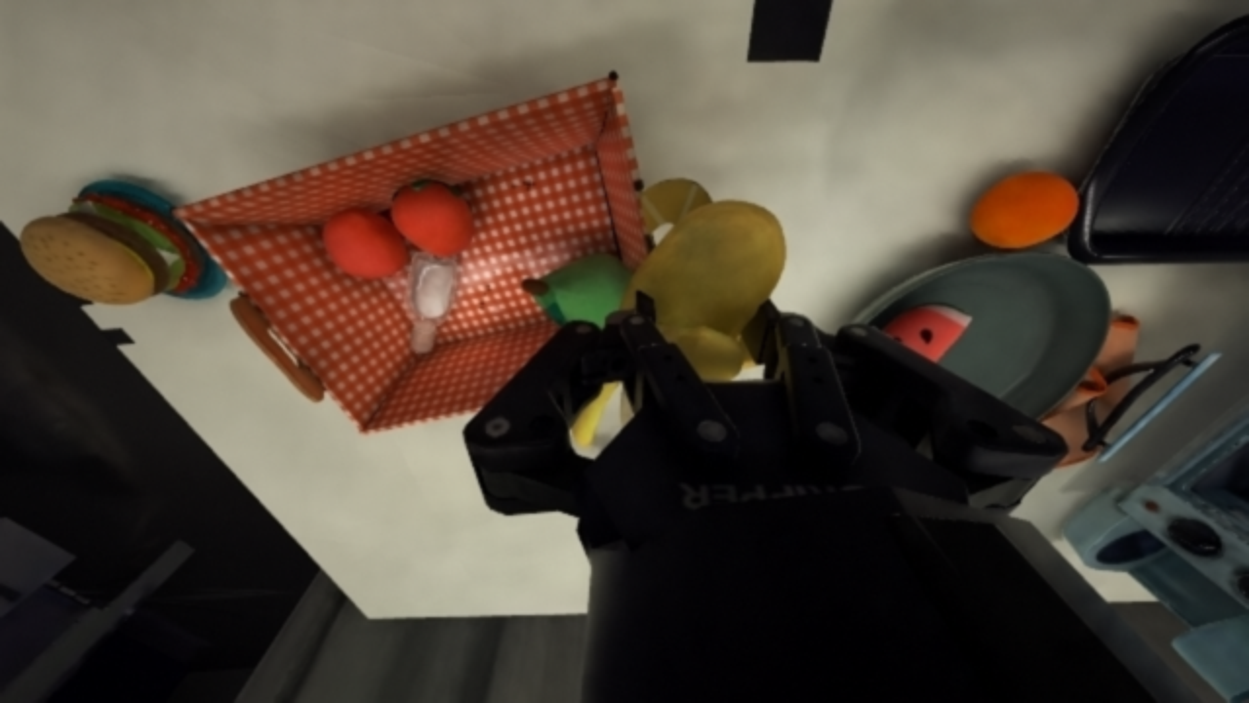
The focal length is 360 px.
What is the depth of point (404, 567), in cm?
59.6
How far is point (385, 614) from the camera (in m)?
0.68
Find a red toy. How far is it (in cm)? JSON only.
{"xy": [432, 211], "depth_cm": 24.0}
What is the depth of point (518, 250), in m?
0.31
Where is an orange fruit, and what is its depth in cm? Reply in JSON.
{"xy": [1045, 207], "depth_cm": 25.9}
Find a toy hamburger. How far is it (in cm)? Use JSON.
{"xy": [108, 266], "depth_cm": 26.0}
